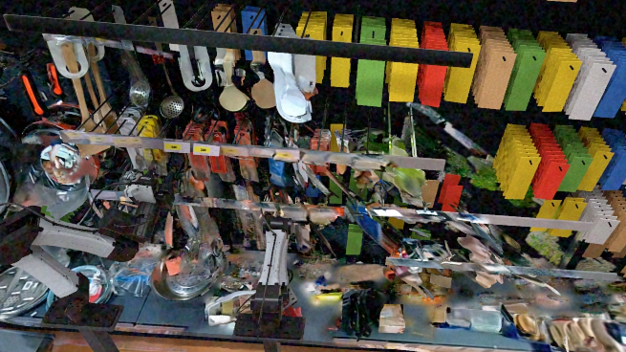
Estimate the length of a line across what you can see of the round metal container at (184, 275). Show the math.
True span ~ 27.2 cm
Edges: (151, 277), (218, 274)
Apparent span = sqrt((218 - 151)**2 + (277 - 274)**2) = 67 px
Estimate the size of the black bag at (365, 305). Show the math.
True span ~ 16.4 cm
Edges: (364, 331), (366, 289)
Apparent span = sqrt((366 - 364)**2 + (331 - 289)**2) = 42 px
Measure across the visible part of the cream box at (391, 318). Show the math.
True span ~ 11.1 cm
Edges: (391, 304), (391, 332)
Apparent span = 332 - 304 = 28 px
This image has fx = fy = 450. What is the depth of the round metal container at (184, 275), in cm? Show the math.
Depth = focal length * true span / apparent span = 450 * 27.2 / 67 = 182.7 cm
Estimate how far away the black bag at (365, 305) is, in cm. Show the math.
Depth = focal length * true span / apparent span = 450 * 16.4 / 42 = 175.7 cm
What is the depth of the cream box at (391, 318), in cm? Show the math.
Depth = focal length * true span / apparent span = 450 * 11.1 / 28 = 178.4 cm
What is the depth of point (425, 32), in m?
1.253
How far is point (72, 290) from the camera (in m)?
1.231
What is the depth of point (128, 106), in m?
1.394
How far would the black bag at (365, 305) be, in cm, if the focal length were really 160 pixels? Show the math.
Depth = focal length * true span / apparent span = 160 * 16.4 / 42 = 62.5 cm
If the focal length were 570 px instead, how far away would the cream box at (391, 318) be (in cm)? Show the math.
Depth = focal length * true span / apparent span = 570 * 11.1 / 28 = 226.0 cm
